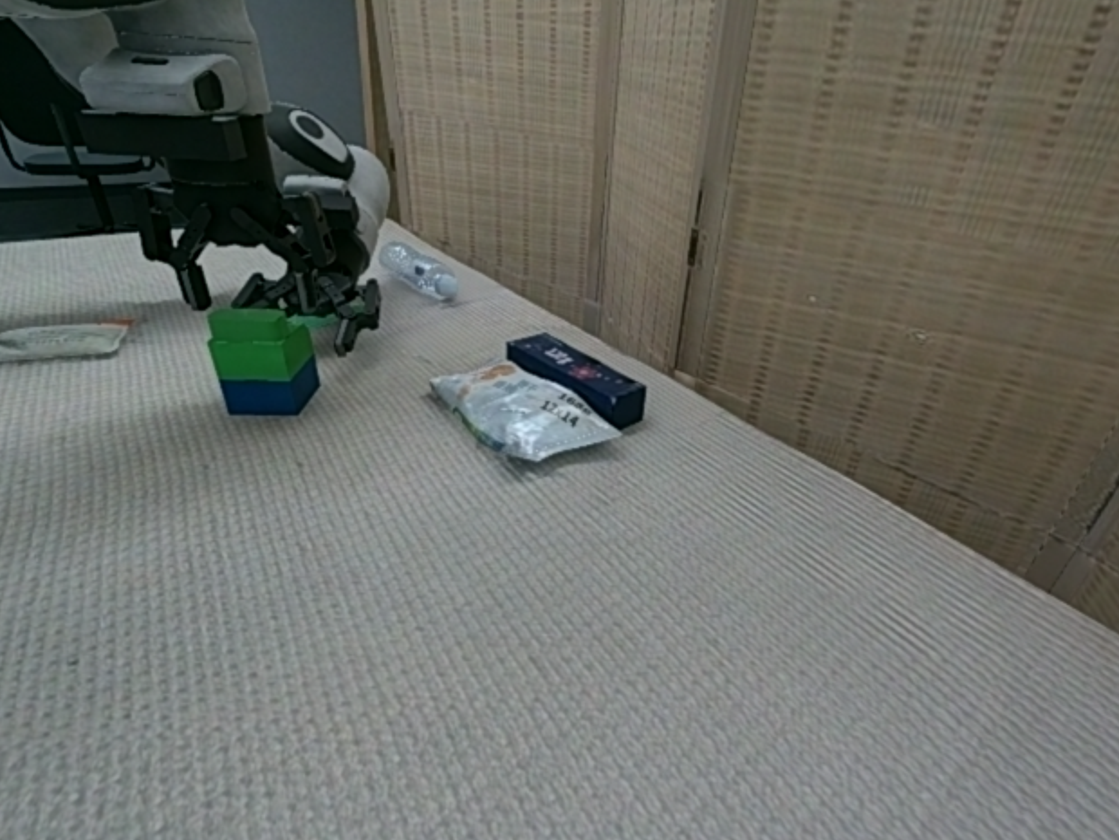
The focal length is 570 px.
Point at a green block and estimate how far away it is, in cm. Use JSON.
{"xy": [275, 351], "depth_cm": 50.8}
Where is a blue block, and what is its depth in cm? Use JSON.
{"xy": [255, 401], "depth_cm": 53.2}
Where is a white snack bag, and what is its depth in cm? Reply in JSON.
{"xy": [549, 416], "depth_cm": 51.8}
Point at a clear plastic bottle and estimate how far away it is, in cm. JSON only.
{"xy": [426, 273], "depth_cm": 80.6}
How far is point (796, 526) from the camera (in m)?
0.45
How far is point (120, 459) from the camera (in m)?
0.47
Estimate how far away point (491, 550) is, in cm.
40.7
